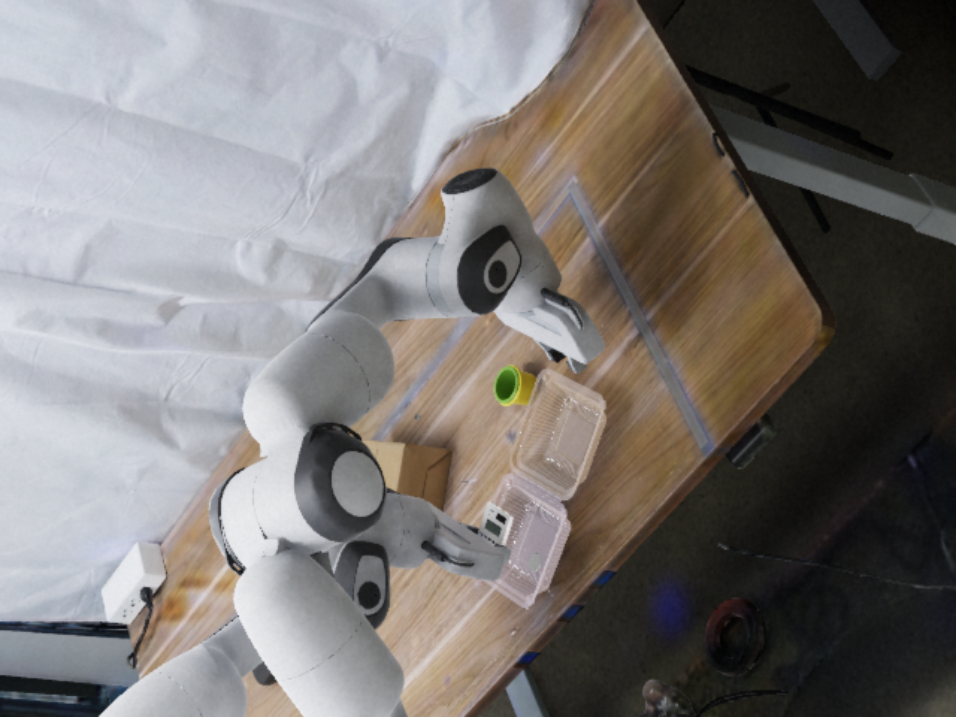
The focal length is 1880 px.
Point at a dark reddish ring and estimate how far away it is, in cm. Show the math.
Location: (744, 610)
Endpoints: (734, 597), (734, 676)
Size in the image = 676 - 597 = 79 px
True size: about 13.7 cm
Distance from the camera = focal length * true size / size in the image = 1880 * 13.7 / 79 = 326.0 cm
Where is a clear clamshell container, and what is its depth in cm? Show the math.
Location: (571, 433)
Endpoints: (503, 594), (578, 383)
Size in the image = sqrt((578 - 503)^2 + (594 - 383)^2) = 224 px
True size: about 28.8 cm
Distance from the camera = focal length * true size / size in the image = 1880 * 28.8 / 224 = 241.7 cm
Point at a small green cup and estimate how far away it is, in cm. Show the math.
Location: (504, 389)
Endpoints: (507, 366), (507, 402)
Size in the image = 402 - 366 = 36 px
True size: about 5.0 cm
Distance from the camera = focal length * true size / size in the image = 1880 * 5.0 / 36 = 261.1 cm
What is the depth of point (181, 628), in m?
3.130
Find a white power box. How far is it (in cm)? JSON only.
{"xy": [121, 593], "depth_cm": 321.7}
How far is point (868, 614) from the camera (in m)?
3.098
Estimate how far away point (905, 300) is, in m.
3.157
